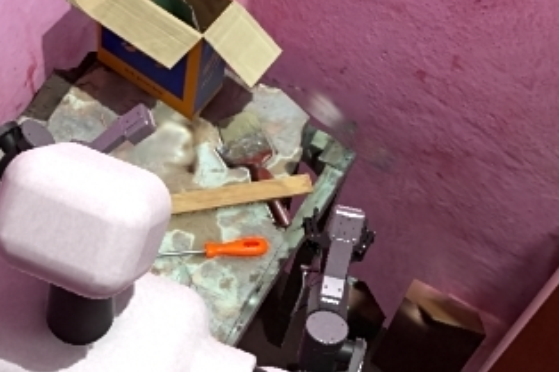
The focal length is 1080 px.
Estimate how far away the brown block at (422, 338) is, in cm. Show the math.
True span ≈ 18.3 cm
Edges: (391, 322), (466, 362)
Apparent span = √((466 − 391)² + (362 − 322)²) = 85 px
Depth = focal length × true span ÷ apparent span = 1080 × 18.3 ÷ 85 = 232.5 cm
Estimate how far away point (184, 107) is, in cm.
190.1
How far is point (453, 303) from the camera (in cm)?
223.6
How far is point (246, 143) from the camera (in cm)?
189.2
